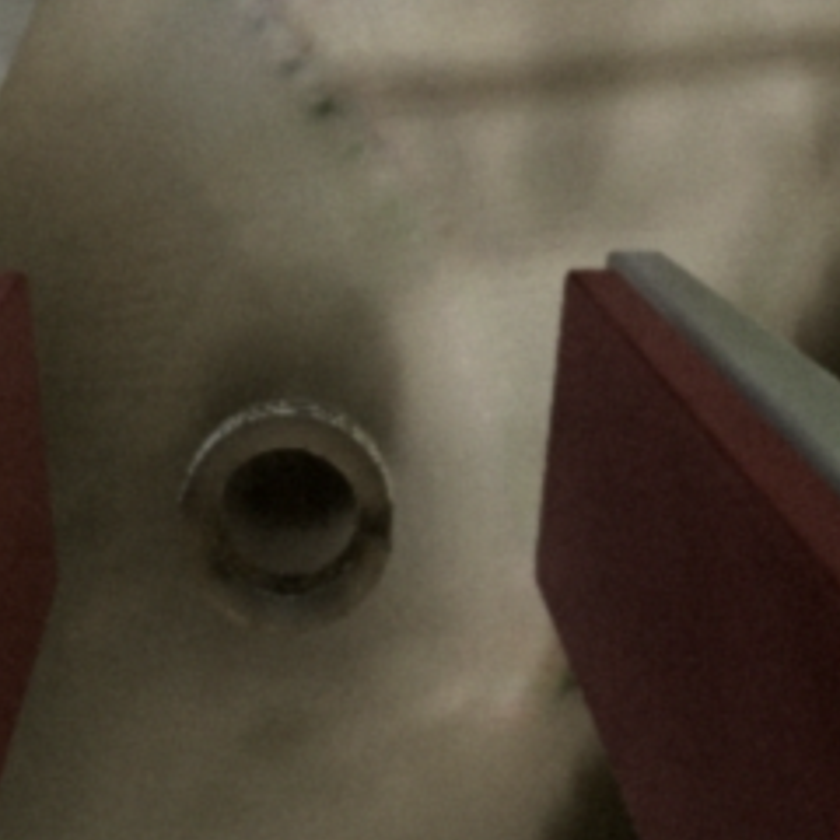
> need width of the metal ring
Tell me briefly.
I'd estimate 0.018 m.
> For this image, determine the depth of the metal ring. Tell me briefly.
0.093 m or so.
